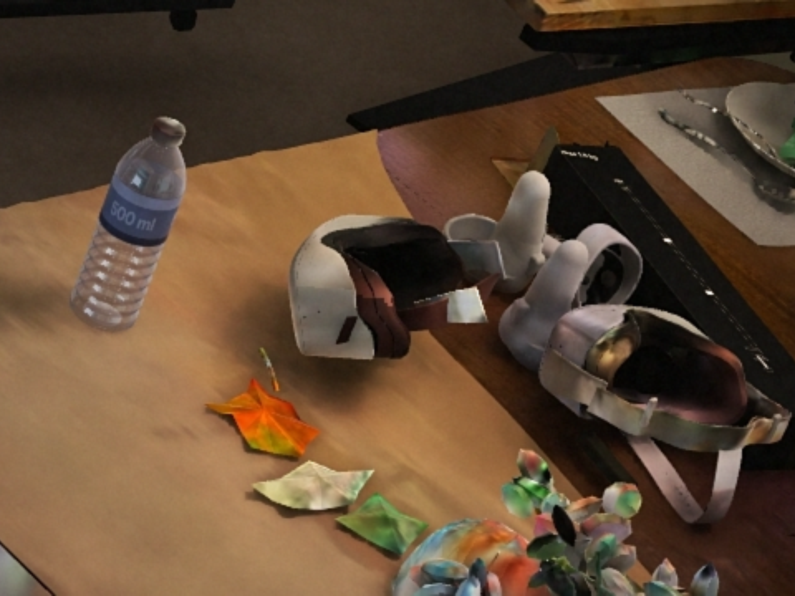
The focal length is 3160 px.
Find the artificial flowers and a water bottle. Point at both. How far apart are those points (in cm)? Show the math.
Artificial flowers: pixel (570, 535), depth ≈ 243.9 cm
Water bottle: pixel (139, 182), depth ≈ 267.3 cm
Offset across the image ≈ 44.4 cm
Depth offset = 267.3 - 243.9 = 23.4 cm
Straight-line distance = sqrt(offset across the image^2 + depth offset^2) = sqrt(44.4^2 + 23.4^2) = 50.2 cm
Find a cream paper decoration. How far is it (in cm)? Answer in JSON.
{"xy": [338, 489], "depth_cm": 264.4}
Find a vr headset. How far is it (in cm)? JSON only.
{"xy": [340, 285], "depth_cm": 274.9}
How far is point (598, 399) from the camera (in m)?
2.79
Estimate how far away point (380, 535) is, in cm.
262.0
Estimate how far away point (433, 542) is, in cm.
255.9
